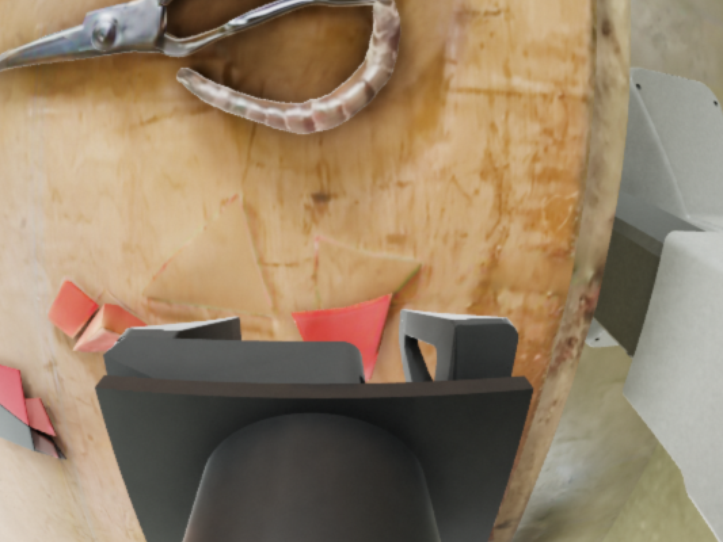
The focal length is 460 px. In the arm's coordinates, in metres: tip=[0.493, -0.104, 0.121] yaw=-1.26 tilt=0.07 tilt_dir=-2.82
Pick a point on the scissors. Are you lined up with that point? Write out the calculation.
Scissors: at (120, 23)
Spot straight below the gripper: (321, 285)
Gap right in the picture: about -0.096 m
Gap up in the picture: about 0.140 m
Picture right, in the arm's axes = (cos(yaw), sin(yaw)) = (cos(-1.26), sin(-1.26)) = (0.306, -0.952)
Picture up, in the arm's axes = (-sin(yaw), cos(yaw)) = (0.952, 0.306)
Move = gap right * picture right + gap up * picture up = -0.096 * (0.306, -0.952) + 0.140 * (0.952, 0.306) = (0.104, 0.134) m
Goal = tip + move = (0.493, -0.104) + (0.104, 0.134) = (0.597, 0.030) m
Distance to move = sqrt(0.104^2 + 0.134^2) = 0.170 m
Lined up (within 0.02 m)? 0.170 >= 0.02, so no
